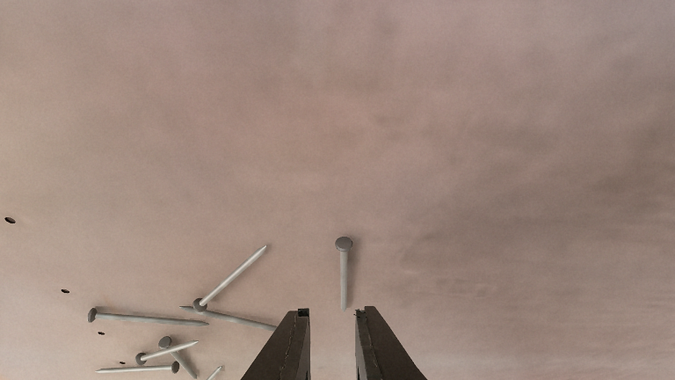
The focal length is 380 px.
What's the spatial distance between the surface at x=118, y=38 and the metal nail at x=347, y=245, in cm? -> 6.7
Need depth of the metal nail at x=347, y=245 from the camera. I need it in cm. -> 10.0
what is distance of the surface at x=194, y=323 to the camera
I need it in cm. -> 13.2
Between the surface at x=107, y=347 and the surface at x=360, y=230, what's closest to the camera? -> surface at x=360, y=230
